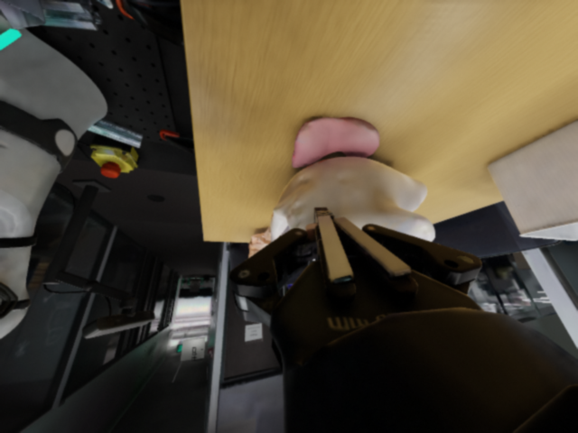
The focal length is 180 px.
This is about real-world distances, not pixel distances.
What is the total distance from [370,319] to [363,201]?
0.18 m

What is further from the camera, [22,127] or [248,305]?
[22,127]

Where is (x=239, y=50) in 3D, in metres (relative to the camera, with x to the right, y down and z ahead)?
(-0.052, -0.174, 0.187)

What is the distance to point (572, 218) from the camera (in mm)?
285

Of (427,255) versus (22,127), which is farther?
(22,127)

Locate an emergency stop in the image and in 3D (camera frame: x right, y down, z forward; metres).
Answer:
[108, 149], at (-0.431, -0.161, 0.425)

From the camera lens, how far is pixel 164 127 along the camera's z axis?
0.41m

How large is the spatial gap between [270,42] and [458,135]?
34.7 centimetres

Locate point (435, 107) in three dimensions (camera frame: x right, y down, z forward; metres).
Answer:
(0.216, -0.160, 0.261)

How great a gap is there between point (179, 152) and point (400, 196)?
54.9 centimetres

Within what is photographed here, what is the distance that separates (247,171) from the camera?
0.37m

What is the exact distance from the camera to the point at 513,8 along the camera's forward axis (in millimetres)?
170

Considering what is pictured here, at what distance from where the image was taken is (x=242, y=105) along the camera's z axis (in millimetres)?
241

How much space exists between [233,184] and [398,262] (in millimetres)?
386

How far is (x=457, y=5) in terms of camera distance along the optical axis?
0.545 ft

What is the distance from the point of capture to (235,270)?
3.48 inches

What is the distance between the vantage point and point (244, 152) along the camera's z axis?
0.32 m

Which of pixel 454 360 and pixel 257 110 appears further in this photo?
pixel 257 110
